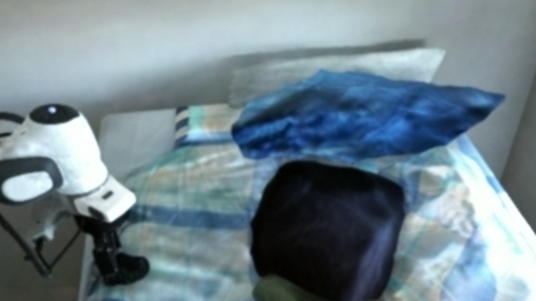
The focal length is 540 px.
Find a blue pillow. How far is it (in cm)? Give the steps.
Position in the image: (321, 126)
Edges: (241, 112), (481, 122)
Size in pixels = √((481 − 241)² + (122 − 112)²) = 240 px
Actual size ≈ 62.5 cm
Depth = focal length × actual size ÷ size in pixels = 540 × 62.5 ÷ 240 = 140.6 cm
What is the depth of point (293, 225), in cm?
110.1
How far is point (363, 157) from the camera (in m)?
1.317
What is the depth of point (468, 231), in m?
1.039
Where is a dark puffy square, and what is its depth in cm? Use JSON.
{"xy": [326, 242], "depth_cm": 102.5}
